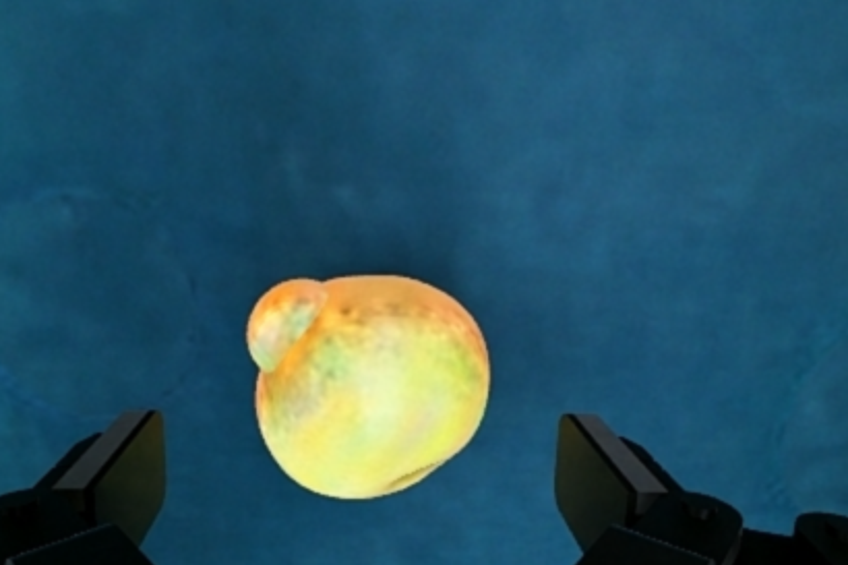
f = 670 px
(1) Do you know how far the fingertips are from the yellow pear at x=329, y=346?
Solution: 4.0 centimetres.
(2) What is the remaining forward travel for the fingers to reach the spot at x=284, y=464?
Solution: 4.8 centimetres.
(3) Work out how far left or right the spot at x=284, y=464 is from the claw.
Solution: Left by 2.4 centimetres.
(4) Report the spot at x=381, y=365's offset above or below the gripper's aim line in the tool frame.
Solution: Up by 0.7 centimetres.
